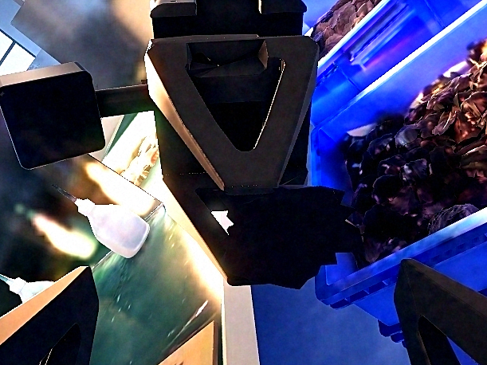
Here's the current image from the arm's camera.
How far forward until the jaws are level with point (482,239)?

Roughly 27.1 centimetres.

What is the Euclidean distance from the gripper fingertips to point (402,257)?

Roughly 40.8 centimetres.

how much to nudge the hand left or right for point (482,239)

Right: 25.8 centimetres.

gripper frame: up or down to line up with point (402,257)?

Down.

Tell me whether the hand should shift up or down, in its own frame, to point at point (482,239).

Down.

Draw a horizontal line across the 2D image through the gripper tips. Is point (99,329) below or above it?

Below.

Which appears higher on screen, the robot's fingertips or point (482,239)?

Point (482,239).

